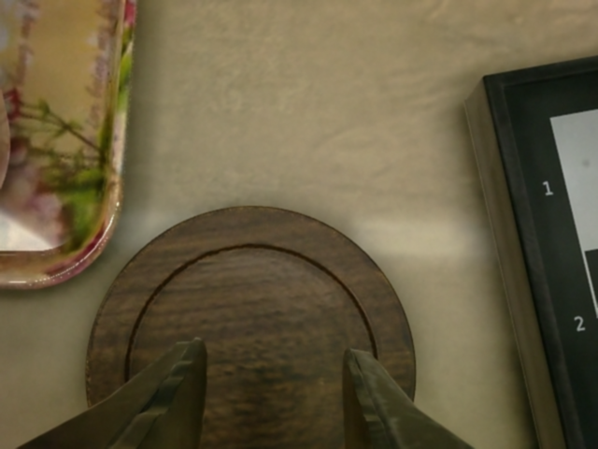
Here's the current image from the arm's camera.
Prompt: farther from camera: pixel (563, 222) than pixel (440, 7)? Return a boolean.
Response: False

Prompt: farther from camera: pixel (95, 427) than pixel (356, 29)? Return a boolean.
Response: False

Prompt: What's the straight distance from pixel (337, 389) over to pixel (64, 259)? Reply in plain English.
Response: The direct distance between pixel (337, 389) and pixel (64, 259) works out to 8.3 cm.

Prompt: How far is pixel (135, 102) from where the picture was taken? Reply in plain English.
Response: Pixel (135, 102) sits 21.1 cm from the camera.

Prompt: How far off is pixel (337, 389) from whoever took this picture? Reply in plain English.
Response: The distance between the lens and pixel (337, 389) is 19.2 cm.

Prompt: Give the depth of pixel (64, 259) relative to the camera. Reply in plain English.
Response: Measured from the camera, pixel (64, 259) is 19.3 cm away.

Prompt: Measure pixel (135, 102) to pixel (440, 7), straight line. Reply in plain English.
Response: The estimated distance from pixel (440, 7) to pixel (135, 102) is 9.7 cm.

